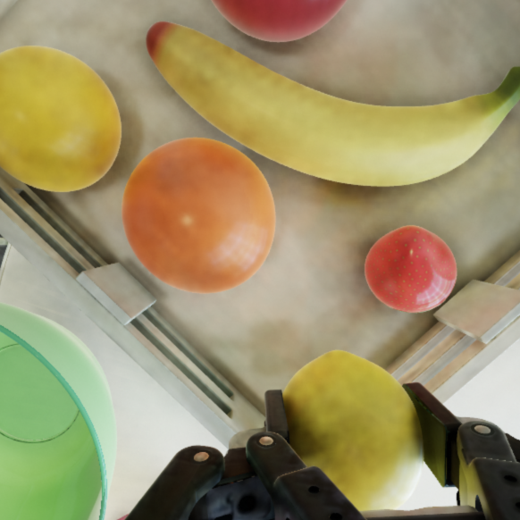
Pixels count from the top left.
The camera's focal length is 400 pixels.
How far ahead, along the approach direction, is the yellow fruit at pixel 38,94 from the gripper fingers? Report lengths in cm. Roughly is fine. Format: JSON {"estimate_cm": 2}
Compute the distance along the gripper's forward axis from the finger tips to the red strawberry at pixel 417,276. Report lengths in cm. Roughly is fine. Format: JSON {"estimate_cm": 3}
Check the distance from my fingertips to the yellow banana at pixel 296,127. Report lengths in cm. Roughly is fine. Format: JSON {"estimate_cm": 12}
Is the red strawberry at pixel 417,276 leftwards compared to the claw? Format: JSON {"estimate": false}
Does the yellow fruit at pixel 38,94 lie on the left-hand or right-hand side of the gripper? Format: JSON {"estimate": "left"}
